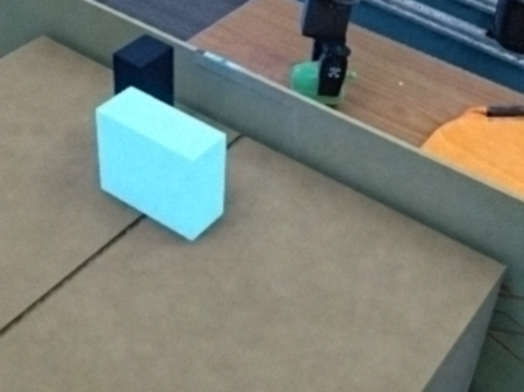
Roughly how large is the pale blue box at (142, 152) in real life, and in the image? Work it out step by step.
True size ≈ 10.9 cm
Opposite edges: (97, 130), (223, 194)
Size in pixels = sqrt((223 - 97)^2 + (194 - 130)^2) = 141 px
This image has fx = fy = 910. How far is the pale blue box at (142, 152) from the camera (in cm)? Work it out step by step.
Distance from the camera = focal length * true size / size in pixels = 910 * 10.9 / 141 = 70.3 cm
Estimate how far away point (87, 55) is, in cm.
89.0
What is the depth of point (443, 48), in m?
1.18
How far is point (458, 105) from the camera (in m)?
1.01
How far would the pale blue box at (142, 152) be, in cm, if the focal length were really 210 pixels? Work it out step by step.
Distance from the camera = focal length * true size / size in pixels = 210 * 10.9 / 141 = 16.2 cm
